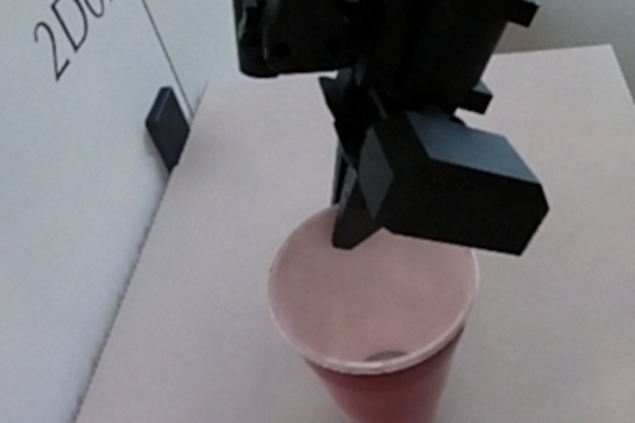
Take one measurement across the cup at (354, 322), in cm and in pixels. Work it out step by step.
Real size: about 8.6 cm
Opposite edges: (266, 293), (453, 355)
Size in the image = sqrt((453 - 266)^2 + (355 - 293)^2) = 197 px
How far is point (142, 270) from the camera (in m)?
0.482
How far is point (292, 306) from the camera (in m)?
0.307
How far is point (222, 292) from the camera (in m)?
0.457
